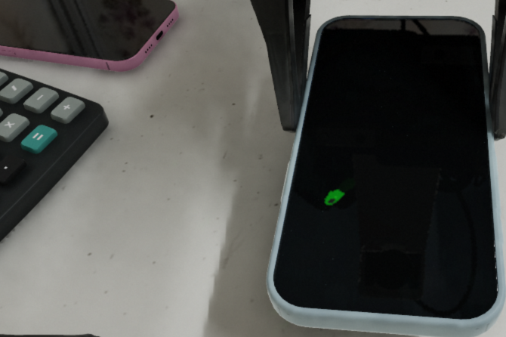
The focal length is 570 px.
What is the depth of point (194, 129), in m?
0.298
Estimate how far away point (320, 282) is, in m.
0.178
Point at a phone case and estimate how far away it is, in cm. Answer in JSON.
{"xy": [393, 323], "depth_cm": 16.8}
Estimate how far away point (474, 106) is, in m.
0.219
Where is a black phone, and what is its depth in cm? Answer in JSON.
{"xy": [417, 159], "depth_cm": 20.5}
